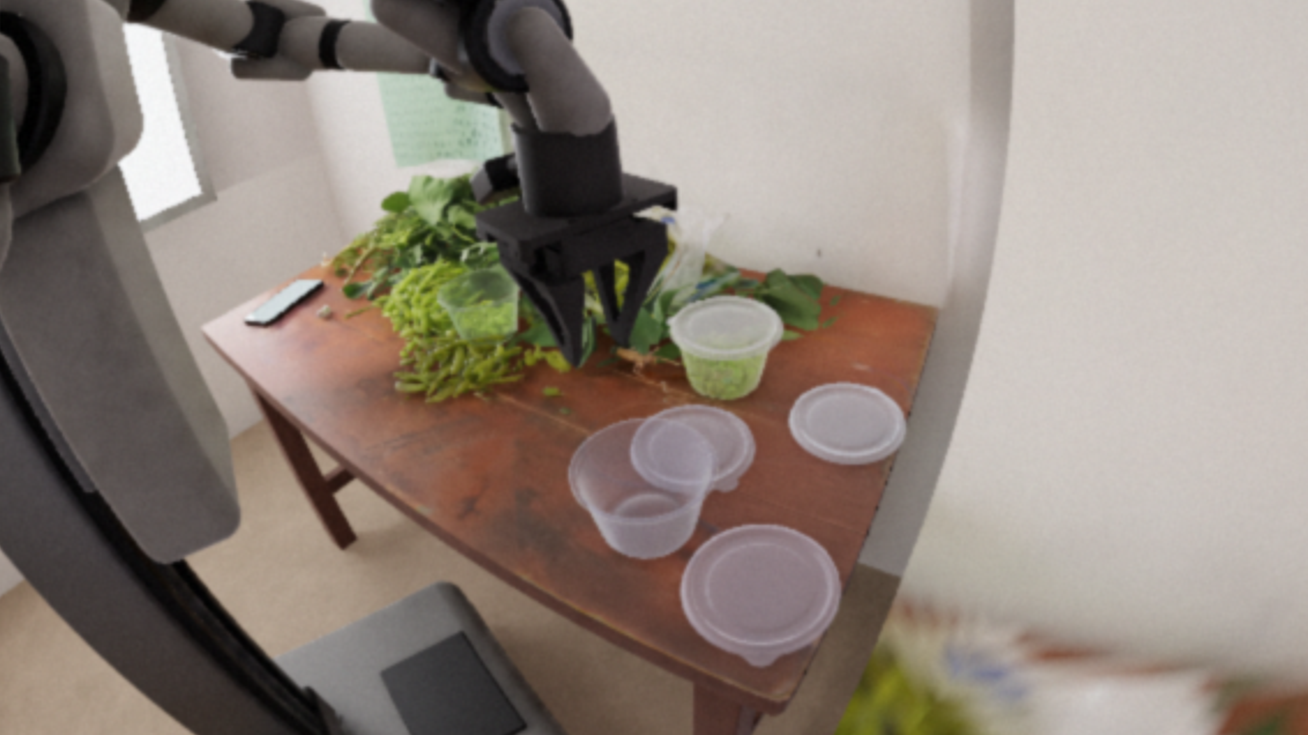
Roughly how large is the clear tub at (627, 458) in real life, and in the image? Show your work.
Actual span: about 11.4 cm
Opposite edges: (598, 529), (697, 429)
Span in the image = sqrt((697 - 598)^2 + (529 - 429)^2) = 141 px
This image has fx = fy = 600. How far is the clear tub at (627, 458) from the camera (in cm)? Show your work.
Distance = focal length * actual span / span in the image = 600 * 11.4 / 141 = 48.5 cm
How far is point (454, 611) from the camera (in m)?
0.832
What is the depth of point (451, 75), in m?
0.282
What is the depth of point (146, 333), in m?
0.313
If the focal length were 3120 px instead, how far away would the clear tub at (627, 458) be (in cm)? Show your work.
Distance = focal length * actual span / span in the image = 3120 * 11.4 / 141 = 252.3 cm
